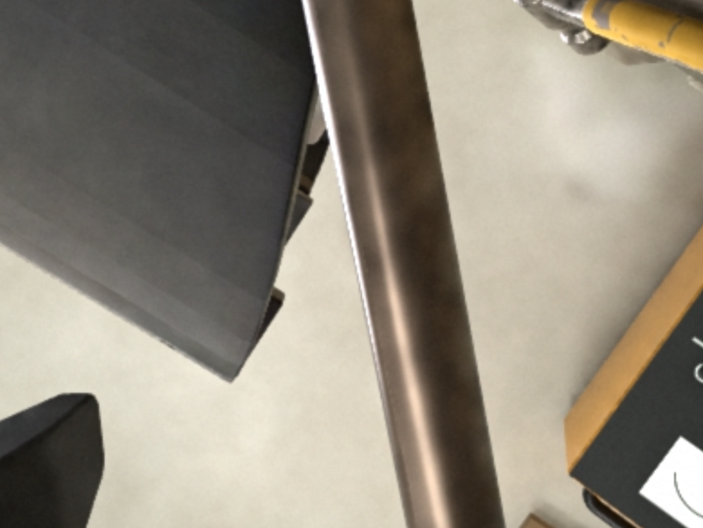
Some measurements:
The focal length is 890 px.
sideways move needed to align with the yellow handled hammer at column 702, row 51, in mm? 136 right
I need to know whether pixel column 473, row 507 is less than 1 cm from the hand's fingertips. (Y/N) N
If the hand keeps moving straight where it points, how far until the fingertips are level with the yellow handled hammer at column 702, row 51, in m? 0.328
